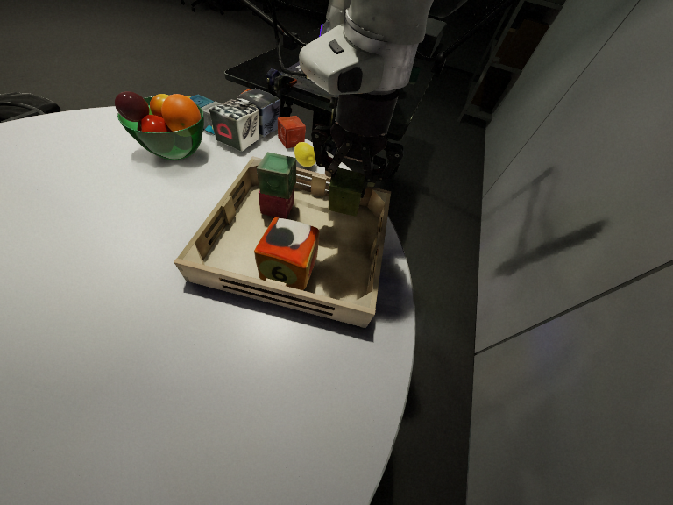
Any idea how wide the green cube near (x=343, y=198) is (millimetres)? Number only. Answer: 53
How do the multicoloured block near (x=273, y=252) and the dark purple plum near (x=128, y=108) compare, which is closer to the camera? Answer: multicoloured block
Length of the green cube near (x=343, y=198) (millimetres)? Number only. Answer: 76
Any idea how far the magenta cube near (x=279, y=204) is from the dark purple plum near (x=128, y=108) (millimetres)? Number only. Answer: 340
i need the depth for the green cube near (x=343, y=198)
Answer in millimetres. Number only. Answer: 427
